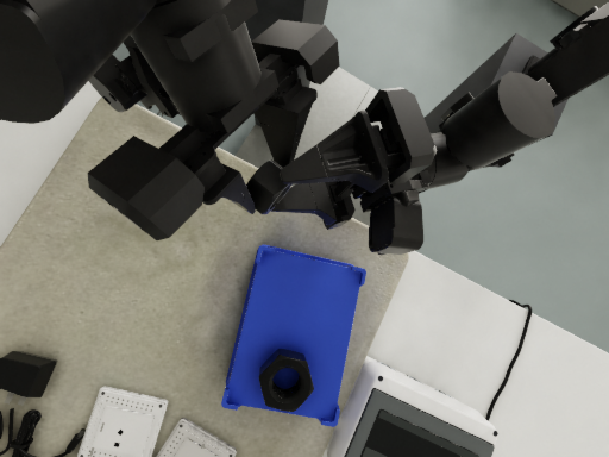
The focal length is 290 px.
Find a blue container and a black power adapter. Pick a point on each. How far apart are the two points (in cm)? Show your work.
Blue container: at (318, 311), depth ≈ 35.4 cm
Black power adapter: at (30, 376), depth ≈ 33.7 cm
Difference in the image plane ≈ 34.3 cm
Depth difference = 35.4 − 33.7 = 1.7 cm
Straight-line distance = √(difference in the image plane² + depth difference²) = √(34.3² + 1.7²) = 34.3 cm
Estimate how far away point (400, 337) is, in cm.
48.4
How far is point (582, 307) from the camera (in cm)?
127.8
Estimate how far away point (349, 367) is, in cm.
41.0
